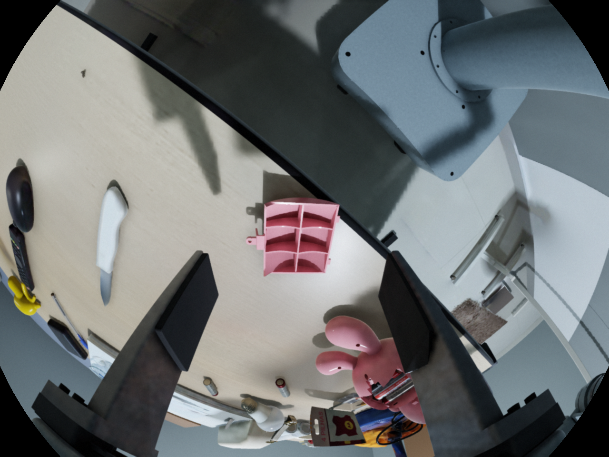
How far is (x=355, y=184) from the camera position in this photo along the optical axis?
939mm

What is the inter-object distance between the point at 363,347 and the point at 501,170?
1297 millimetres

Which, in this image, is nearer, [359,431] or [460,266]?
[359,431]

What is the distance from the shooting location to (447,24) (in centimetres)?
34.9

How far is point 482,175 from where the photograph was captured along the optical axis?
2.994ft

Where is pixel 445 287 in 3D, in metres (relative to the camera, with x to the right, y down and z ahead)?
(0.899, 0.376, 1.252)

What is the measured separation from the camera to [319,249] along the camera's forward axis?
0.551 ft

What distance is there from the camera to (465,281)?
1244 millimetres

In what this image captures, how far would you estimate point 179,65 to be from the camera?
672mm

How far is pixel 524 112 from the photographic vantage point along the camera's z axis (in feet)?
1.75

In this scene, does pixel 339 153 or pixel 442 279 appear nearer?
pixel 339 153

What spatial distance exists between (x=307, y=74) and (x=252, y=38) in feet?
0.87

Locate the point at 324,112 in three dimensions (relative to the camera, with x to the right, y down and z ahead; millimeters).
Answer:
(75, -442, 800)

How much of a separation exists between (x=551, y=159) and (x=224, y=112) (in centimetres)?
116.3

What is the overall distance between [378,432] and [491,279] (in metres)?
1.48

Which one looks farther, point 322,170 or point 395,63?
point 322,170

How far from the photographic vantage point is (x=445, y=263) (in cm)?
115.9
